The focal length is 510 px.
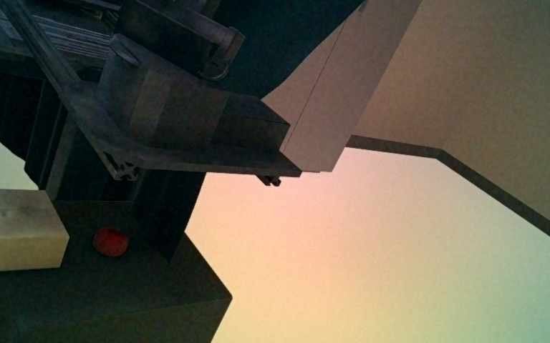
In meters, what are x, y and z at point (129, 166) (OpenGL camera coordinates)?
(-0.122, 0.004, -0.430)

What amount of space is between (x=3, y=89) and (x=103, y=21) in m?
0.639

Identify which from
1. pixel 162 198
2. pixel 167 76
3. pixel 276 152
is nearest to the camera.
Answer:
pixel 167 76

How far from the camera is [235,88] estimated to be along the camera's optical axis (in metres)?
0.684

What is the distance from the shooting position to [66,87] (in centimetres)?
48.2

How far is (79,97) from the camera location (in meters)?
0.475

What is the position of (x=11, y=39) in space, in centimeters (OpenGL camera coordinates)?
(-31.3, 15.7, -61.1)

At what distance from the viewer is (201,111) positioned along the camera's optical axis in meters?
0.456

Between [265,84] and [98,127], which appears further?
[265,84]

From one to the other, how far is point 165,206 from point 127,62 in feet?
1.242

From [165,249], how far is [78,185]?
7.34 inches

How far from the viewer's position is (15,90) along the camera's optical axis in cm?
129.5

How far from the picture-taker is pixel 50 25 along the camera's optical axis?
28.49 inches

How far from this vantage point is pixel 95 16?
0.859 meters

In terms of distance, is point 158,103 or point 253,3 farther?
point 253,3

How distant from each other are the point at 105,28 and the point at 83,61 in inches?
8.57

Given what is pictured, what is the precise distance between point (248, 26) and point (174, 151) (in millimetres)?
275

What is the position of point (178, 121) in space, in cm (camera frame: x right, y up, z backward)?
(-8.4, 4.4, -44.7)

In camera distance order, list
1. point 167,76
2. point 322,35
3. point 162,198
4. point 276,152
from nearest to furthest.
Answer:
point 167,76 → point 276,152 → point 322,35 → point 162,198

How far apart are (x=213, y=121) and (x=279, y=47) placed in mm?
227

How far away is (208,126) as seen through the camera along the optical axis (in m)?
0.470

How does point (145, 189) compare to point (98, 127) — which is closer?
point (98, 127)

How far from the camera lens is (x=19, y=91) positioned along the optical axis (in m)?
1.287
